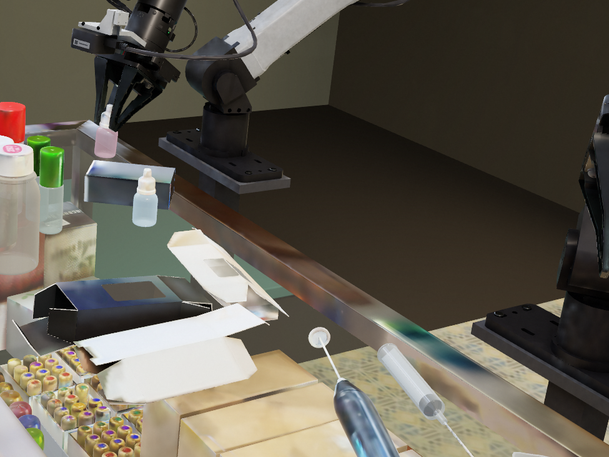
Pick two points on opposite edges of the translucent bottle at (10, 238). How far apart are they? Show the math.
True size ~ 9.9 cm
Edge pixels: (9, 274), (12, 176)
Size in pixels = sqrt((12 - 9)**2 + (274 - 176)**2) = 98 px
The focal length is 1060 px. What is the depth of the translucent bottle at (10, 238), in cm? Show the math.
Distance from the camera = focal length * true size / size in pixels = 1060 * 9.9 / 98 = 107.1 cm
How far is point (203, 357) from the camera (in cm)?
89.3
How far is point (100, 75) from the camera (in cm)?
130.8
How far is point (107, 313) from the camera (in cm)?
91.9
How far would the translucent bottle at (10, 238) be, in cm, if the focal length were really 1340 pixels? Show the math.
Distance from the camera = focal length * true size / size in pixels = 1340 * 9.9 / 98 = 135.4 cm
